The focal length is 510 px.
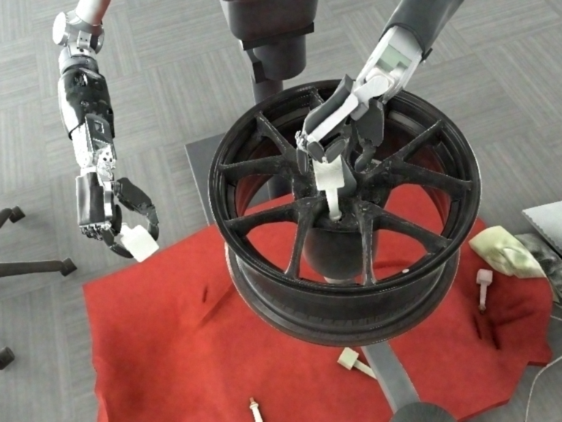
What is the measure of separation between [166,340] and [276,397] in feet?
1.417

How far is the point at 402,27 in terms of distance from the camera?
660 millimetres

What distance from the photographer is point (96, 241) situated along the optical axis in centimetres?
200.0

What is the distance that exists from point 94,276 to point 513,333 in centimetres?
147.4

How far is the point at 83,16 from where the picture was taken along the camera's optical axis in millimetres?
924

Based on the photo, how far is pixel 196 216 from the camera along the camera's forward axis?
2030 mm

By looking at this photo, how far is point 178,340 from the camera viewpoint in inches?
63.11

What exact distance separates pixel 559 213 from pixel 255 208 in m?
1.030

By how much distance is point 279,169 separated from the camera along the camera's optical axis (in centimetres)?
89.2

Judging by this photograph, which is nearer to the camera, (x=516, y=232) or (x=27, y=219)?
(x=516, y=232)

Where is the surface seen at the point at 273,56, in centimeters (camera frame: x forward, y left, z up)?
(119.5, 1.8, 36.1)

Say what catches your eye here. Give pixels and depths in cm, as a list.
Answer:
- yellow green cloth (495, 239): 168.3 cm
- white block-headed rod (484, 281): 174.1 cm

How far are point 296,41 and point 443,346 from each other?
3.082 ft

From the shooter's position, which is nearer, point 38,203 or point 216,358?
point 216,358

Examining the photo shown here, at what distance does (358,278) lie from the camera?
1.542m

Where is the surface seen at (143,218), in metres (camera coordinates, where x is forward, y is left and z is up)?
(2.041, 0.550, -0.031)

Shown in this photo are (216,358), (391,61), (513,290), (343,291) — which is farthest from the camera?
(513,290)

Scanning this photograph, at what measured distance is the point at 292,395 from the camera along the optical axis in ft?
4.625
